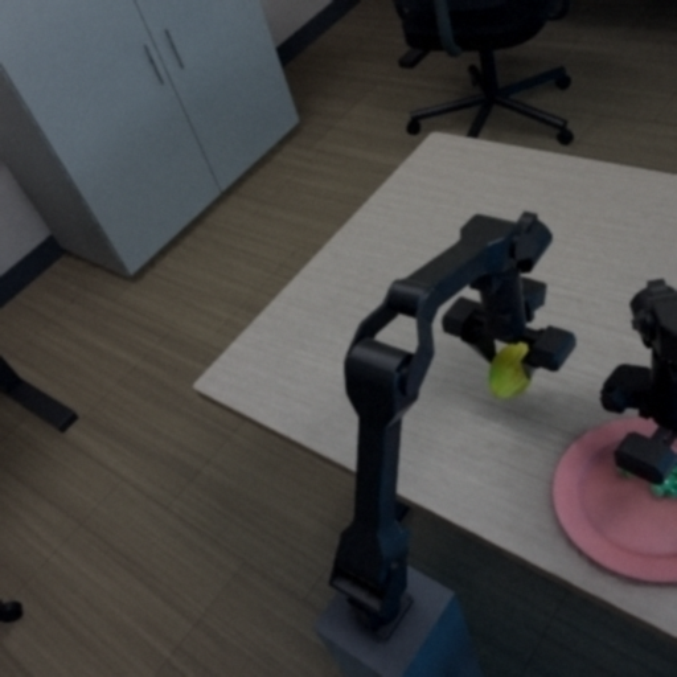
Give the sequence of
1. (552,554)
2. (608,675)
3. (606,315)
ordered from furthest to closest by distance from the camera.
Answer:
(608,675), (606,315), (552,554)

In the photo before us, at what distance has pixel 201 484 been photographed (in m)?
2.090

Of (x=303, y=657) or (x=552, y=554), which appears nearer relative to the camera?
(x=552, y=554)

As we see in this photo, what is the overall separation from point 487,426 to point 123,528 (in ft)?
4.122

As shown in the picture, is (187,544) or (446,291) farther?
(187,544)

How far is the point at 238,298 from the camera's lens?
258.5cm

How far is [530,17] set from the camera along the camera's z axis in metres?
2.380

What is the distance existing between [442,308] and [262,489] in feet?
2.921

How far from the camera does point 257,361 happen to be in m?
1.397

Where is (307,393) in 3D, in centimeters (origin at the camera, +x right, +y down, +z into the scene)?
(-5.3, 9.4, 131.3)

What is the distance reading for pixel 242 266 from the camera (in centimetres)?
269.6

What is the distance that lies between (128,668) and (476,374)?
3.745ft

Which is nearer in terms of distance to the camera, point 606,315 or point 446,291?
point 446,291

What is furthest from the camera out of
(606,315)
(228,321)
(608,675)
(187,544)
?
(228,321)

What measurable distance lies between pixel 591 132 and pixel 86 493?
2.060 m

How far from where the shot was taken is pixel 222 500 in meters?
2.036

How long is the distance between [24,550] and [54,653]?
0.346m

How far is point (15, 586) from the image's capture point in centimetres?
202.1

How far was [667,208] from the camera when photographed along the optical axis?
1392mm

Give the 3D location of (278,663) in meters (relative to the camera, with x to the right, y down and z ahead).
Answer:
(-0.134, 0.722, 1.699)

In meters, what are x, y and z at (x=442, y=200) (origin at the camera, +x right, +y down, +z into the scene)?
(0.214, -0.285, 1.576)

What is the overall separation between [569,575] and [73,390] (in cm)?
190.0

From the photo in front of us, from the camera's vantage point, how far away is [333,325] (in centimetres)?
140.8
